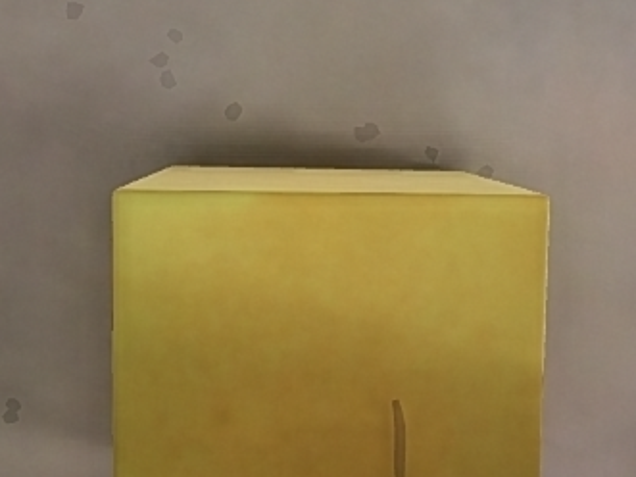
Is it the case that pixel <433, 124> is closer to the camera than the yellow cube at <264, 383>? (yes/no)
no
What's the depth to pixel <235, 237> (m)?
0.120 m
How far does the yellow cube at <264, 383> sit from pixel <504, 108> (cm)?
8.6 cm
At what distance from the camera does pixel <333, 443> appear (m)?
0.125 m
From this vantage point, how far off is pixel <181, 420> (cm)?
12.3 cm
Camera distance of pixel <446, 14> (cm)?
17.5 cm
